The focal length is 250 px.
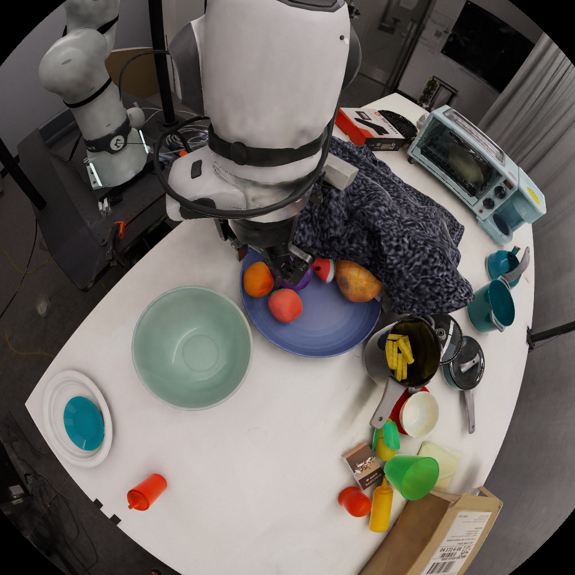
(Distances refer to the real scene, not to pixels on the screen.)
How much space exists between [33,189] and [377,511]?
1.10 meters

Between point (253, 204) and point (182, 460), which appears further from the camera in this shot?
point (182, 460)

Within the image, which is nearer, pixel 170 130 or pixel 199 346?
pixel 170 130

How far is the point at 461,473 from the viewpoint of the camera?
336 mm

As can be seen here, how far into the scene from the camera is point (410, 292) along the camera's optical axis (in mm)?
337

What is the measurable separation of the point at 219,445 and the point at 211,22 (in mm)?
462

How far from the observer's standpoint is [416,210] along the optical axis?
382 mm

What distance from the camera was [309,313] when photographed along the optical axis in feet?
1.39

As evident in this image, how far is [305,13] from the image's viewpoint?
62 millimetres

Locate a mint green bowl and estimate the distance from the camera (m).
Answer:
(208, 328), 0.380 m

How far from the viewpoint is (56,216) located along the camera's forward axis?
468 millimetres

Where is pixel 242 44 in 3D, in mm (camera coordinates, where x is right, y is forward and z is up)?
(-21, 74, 111)

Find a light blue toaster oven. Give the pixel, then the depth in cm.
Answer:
(501, 195), 48.3 cm

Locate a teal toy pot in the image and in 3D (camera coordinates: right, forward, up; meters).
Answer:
[492,300], at (0.517, 0.483, -0.032)

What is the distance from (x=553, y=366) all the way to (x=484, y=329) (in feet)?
1.63

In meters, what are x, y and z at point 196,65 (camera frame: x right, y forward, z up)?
(-0.059, 0.109, 0.143)

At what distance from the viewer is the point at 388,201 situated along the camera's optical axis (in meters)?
0.34

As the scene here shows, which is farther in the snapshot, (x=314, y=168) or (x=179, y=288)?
(x=179, y=288)

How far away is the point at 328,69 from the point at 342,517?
552mm

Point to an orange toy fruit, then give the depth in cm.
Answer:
(262,286), 38.4 cm

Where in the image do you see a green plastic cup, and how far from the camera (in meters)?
(420, 475), 0.299 meters

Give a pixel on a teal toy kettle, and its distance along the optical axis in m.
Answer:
(512, 272), 0.456 m

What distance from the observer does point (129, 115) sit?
0.50m
